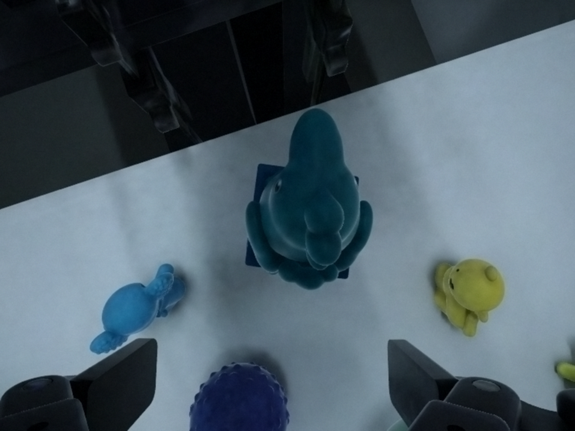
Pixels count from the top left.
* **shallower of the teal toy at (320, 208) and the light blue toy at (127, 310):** the teal toy
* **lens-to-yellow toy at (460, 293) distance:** 24.8 centimeters
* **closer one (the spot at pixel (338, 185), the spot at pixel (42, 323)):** the spot at pixel (338, 185)
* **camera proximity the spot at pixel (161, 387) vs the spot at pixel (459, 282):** the spot at pixel (459, 282)
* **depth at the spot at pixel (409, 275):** 31.1 centimeters
